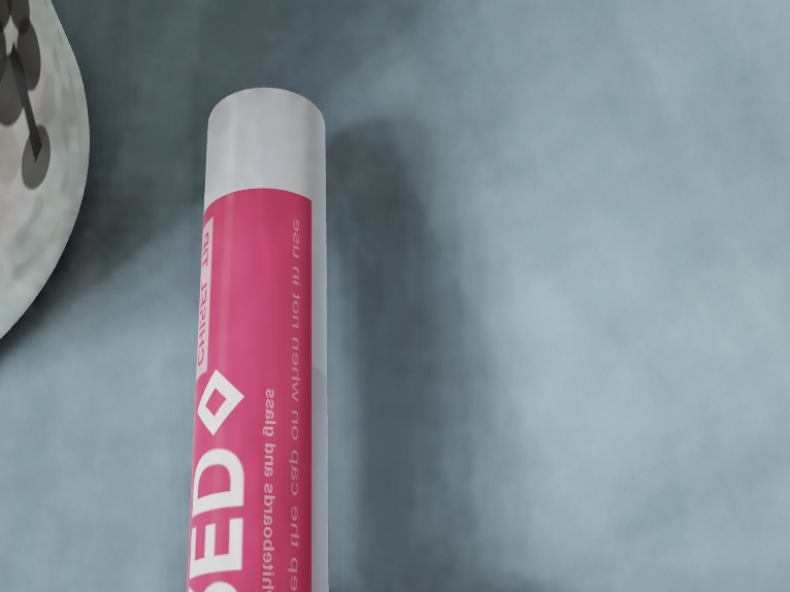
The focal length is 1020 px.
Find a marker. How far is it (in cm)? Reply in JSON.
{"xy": [255, 245], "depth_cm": 12.9}
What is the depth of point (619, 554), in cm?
14.6
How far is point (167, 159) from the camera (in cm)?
17.2
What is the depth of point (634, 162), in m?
0.17
